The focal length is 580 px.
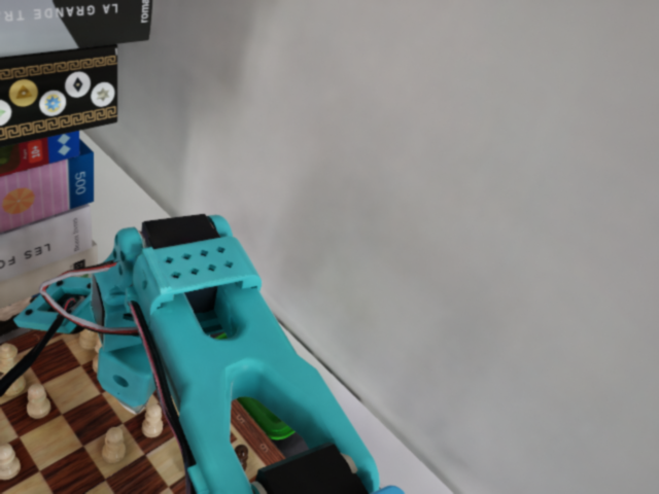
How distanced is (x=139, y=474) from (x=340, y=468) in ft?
0.84

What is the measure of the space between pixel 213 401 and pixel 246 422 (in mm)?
255

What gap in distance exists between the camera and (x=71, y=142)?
417 mm

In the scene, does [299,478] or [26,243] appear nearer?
[299,478]

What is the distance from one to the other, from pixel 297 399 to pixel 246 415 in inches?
9.82

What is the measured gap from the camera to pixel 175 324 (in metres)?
0.24

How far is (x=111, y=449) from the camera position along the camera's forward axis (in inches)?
15.76

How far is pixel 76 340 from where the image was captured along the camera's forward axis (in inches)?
18.45

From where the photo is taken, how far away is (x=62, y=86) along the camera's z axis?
1.046 feet

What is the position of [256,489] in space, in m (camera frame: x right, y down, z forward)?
(-0.024, 0.081, 0.195)

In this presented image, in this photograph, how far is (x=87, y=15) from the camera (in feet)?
0.99

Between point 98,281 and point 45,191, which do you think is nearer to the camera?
point 98,281

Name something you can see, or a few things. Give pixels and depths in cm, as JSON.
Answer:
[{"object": "colourful beach-patterned box", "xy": [61, 176], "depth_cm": 43.1}, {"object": "white pawn", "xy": [115, 440], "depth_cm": 39.2}, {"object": "black box", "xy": [91, 85], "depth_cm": 33.1}, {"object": "large white book", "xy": [18, 247], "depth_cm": 44.0}]

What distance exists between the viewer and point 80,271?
9.95 inches

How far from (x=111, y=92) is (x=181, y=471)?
263 millimetres

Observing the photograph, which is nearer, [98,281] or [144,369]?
[98,281]

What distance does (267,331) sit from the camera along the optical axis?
248 mm

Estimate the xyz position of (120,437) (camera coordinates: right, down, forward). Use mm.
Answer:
(-141, 129, 395)
